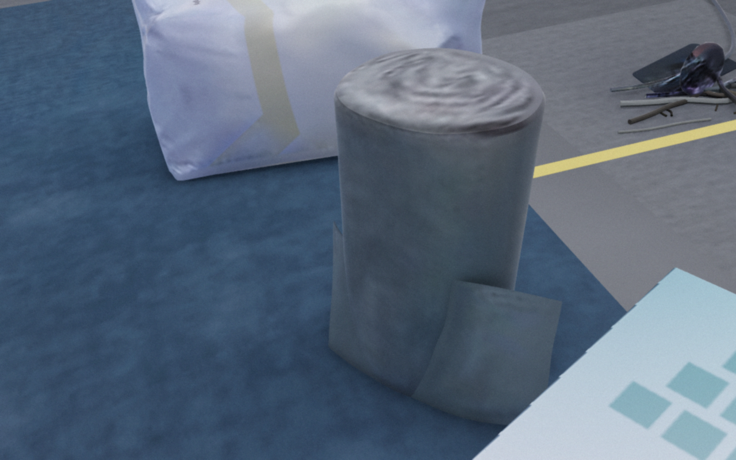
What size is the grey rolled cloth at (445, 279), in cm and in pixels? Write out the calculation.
True size ≈ 14.2 cm
Edges: (443, 411), (451, 48)
Apparent size = √((451 − 443)² + (411 − 48)²) = 363 px
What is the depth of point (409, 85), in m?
0.271
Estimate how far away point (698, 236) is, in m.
1.592
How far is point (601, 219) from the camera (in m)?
1.650
